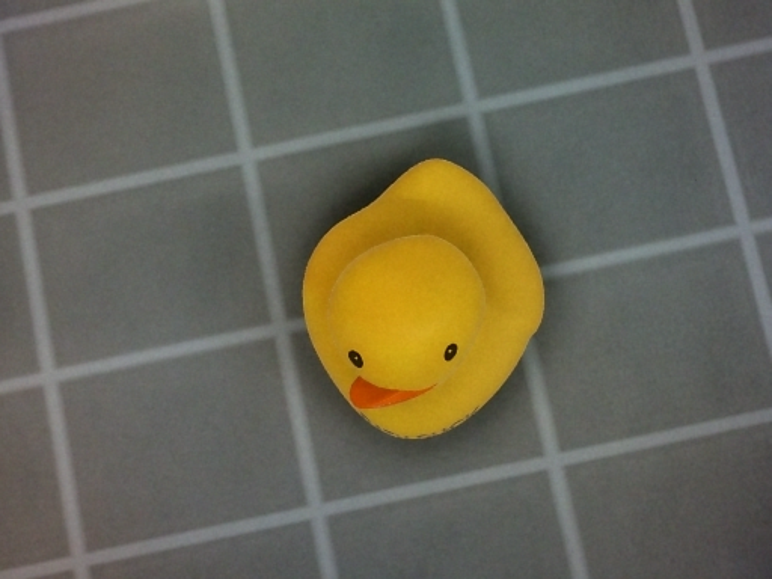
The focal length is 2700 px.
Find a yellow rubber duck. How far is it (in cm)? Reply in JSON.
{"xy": [442, 258], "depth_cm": 50.5}
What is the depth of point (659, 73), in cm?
55.5
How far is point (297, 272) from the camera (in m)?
0.546
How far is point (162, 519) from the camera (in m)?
0.530
